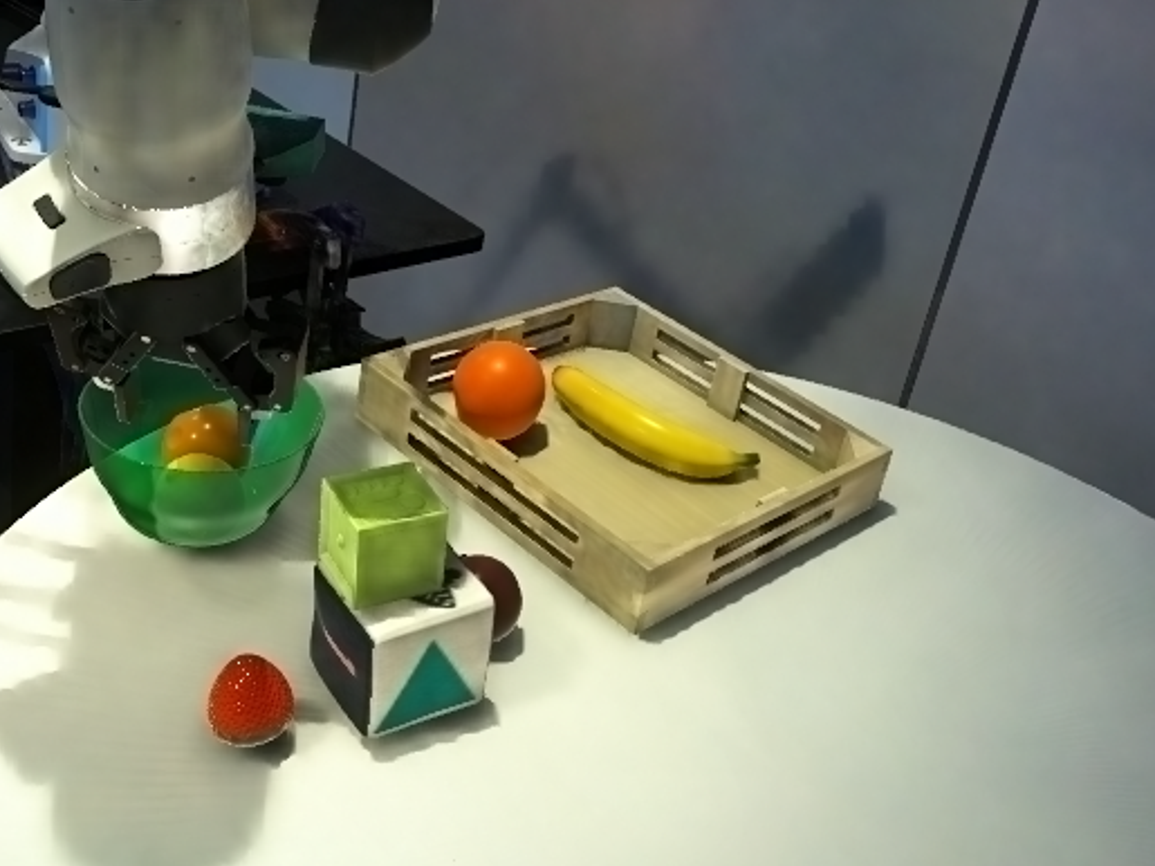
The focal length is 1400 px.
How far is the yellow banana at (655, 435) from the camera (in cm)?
114.3
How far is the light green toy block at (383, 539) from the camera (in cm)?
77.3
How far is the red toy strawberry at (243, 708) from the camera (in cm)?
71.6
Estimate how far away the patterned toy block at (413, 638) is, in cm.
85.1
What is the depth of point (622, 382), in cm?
118.9
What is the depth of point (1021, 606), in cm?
100.6
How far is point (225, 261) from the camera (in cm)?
71.3
